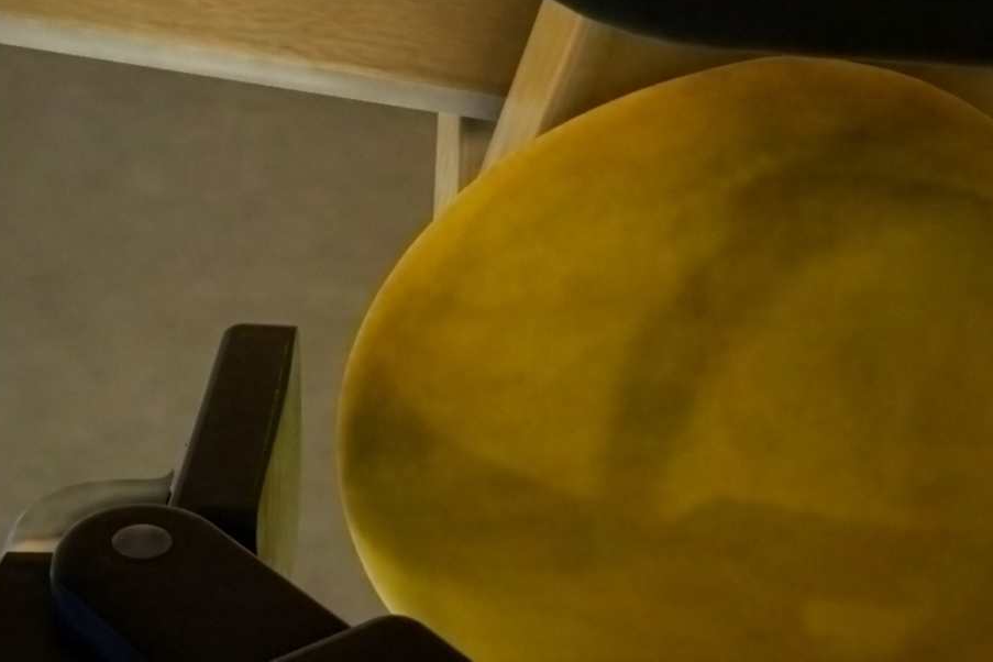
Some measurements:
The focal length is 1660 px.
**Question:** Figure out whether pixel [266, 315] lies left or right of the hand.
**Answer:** left

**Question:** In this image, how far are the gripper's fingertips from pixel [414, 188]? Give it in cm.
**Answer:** 20.6 cm

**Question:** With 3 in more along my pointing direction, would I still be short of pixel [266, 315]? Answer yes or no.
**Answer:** yes

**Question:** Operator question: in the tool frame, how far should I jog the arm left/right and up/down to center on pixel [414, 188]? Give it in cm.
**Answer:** left: 3.9 cm and down: 4.8 cm

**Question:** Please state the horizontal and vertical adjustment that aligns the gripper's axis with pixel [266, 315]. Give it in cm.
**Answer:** left: 6.8 cm and down: 6.4 cm

